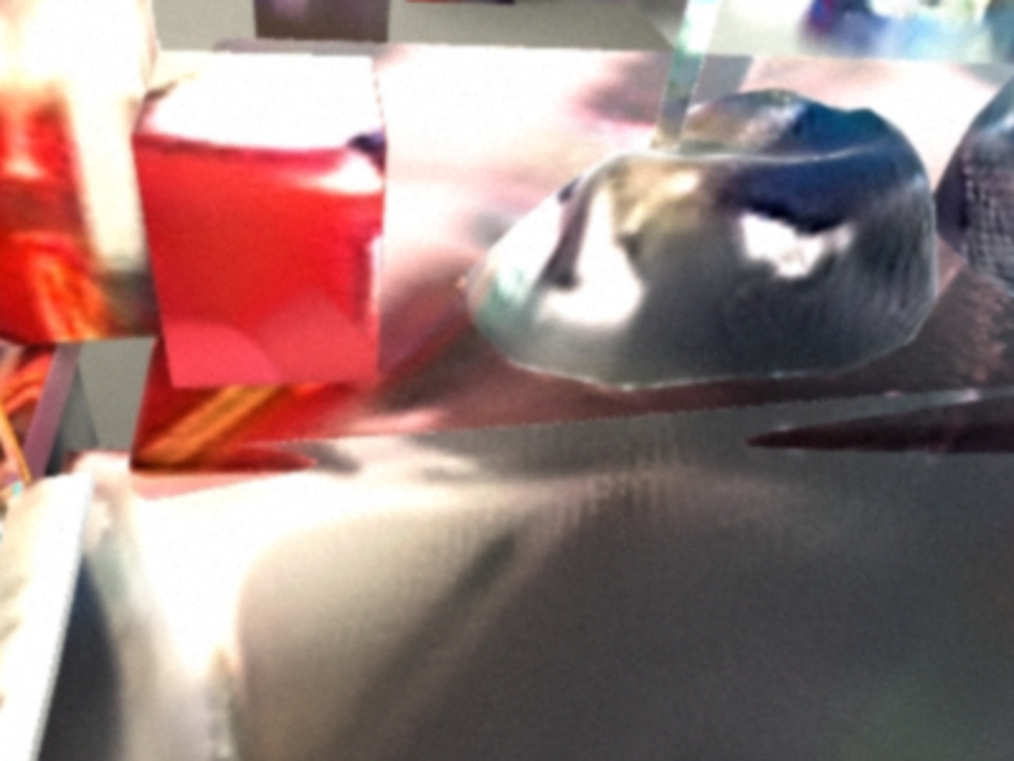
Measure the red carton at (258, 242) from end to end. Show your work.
Actual size ≈ 16.0 cm
Endpoints: (258, 53), (258, 384)
Size in the image = 384 − 53 = 331 px
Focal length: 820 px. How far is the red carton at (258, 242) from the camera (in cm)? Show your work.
Depth = focal length × actual size / size in the image = 820 × 16.0 / 331 = 39.6 cm
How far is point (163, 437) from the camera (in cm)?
38.4
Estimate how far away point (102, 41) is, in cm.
33.6
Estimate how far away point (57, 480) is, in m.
0.368
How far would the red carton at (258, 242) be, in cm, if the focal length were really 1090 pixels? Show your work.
Depth = focal length × actual size / size in the image = 1090 × 16.0 / 331 = 52.7 cm
